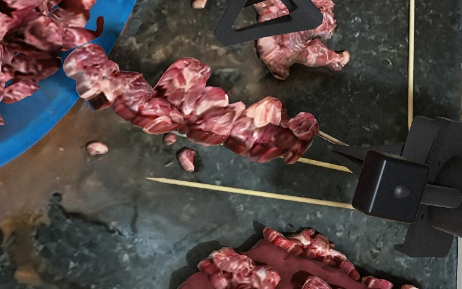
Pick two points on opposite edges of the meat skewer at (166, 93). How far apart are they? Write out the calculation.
Actual span ≈ 22.3 cm
Edge pixels: (63, 66), (341, 141)
Span in pixels = √((341 - 63)² + (141 - 66)²) = 288 px
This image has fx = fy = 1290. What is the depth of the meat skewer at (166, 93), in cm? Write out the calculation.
Depth = focal length · actual span / span in pixels = 1290 · 22.3 / 288 = 99.9 cm
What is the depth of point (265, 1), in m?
1.19
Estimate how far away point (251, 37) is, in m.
0.94
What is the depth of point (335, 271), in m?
1.09
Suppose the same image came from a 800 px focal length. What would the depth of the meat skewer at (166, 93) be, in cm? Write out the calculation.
Depth = focal length · actual span / span in pixels = 800 · 22.3 / 288 = 61.9 cm
